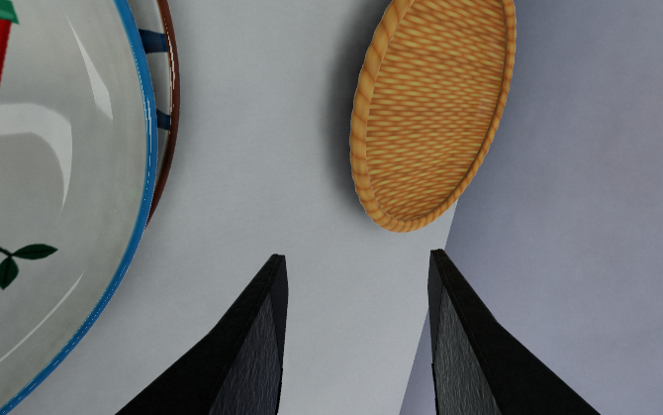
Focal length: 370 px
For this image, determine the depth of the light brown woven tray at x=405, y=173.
About 26.3 cm from the camera.
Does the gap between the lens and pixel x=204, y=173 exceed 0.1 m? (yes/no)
Yes
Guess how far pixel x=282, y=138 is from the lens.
Pixel x=282, y=138 sits about 19.2 cm away.
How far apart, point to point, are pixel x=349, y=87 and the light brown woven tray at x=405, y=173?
Straight line: 8.1 cm.
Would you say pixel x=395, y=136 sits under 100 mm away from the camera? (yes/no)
No
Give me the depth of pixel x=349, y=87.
About 20.9 cm from the camera.
